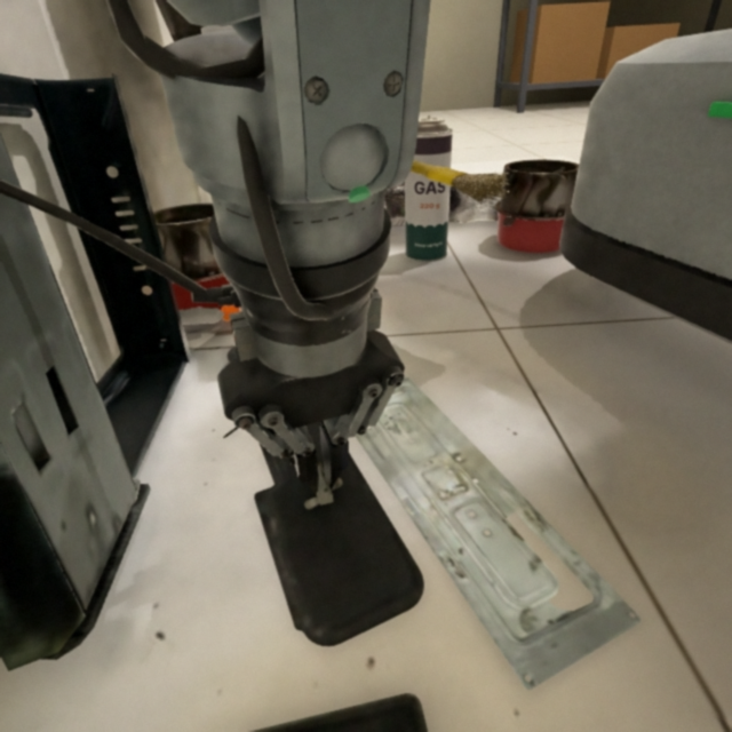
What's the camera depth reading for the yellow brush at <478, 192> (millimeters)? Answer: 407
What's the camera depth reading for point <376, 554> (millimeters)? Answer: 288
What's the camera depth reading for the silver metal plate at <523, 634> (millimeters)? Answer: 249
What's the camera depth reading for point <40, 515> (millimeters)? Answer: 201
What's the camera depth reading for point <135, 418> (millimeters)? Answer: 408
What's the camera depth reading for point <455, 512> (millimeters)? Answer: 317
